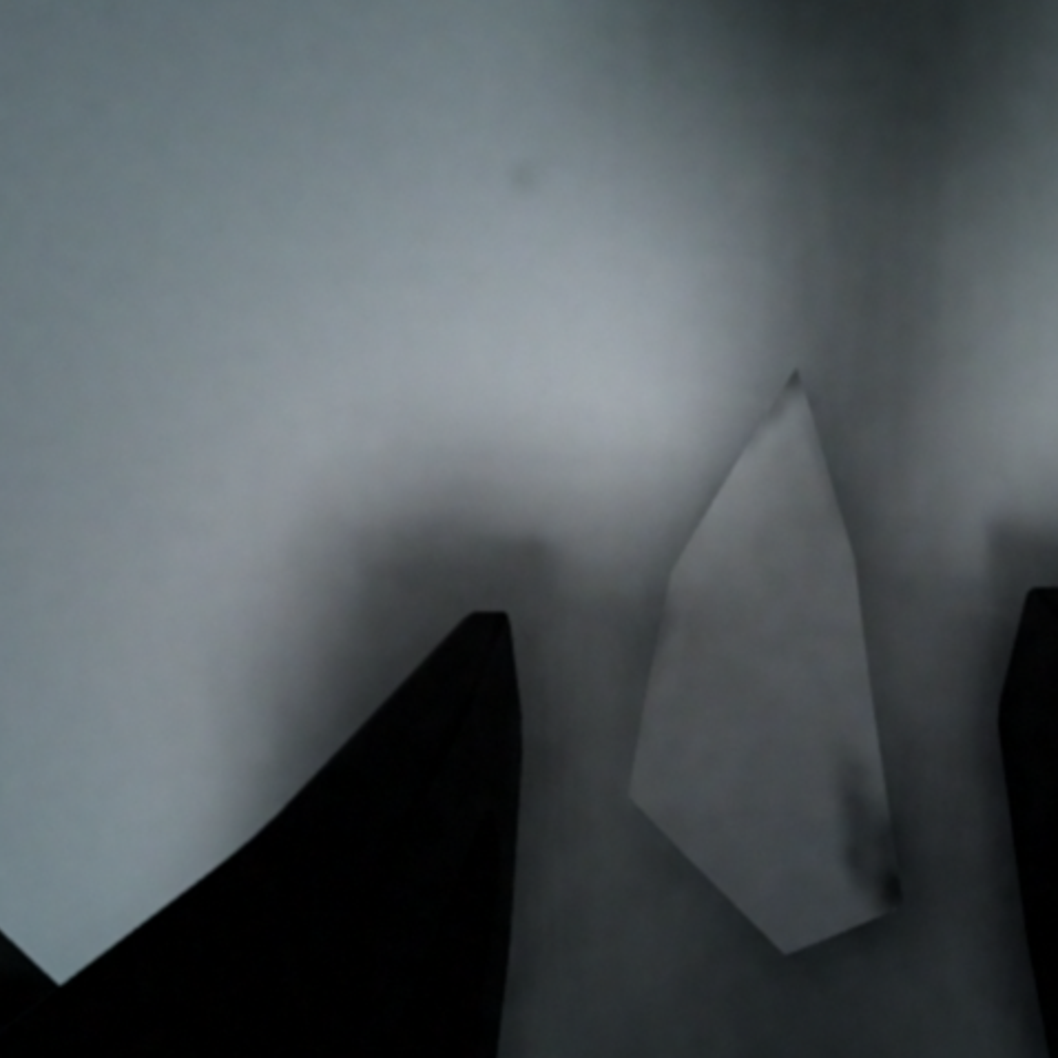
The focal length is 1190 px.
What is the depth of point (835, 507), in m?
0.10
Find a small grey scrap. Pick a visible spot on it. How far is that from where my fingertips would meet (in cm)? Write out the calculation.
Where the fingertips would meet: at (761, 662), depth: about 9.3 cm
Small grey scrap: at (744, 709), depth: about 10.1 cm
Ahead = object depth - fingertip depth = 10.1 - 9.3 = 0.8 cm
Right of the fingertips: about -0.1 cm
Down from the fingertips: about 0.4 cm
Distance = sqrt(ahead^2 + right^2 + down^2) = sqrt(0.8^2 + (-0.1)^2 + 0.4^2) = 0.9 cm
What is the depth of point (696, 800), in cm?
10.1
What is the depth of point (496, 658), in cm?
8.3
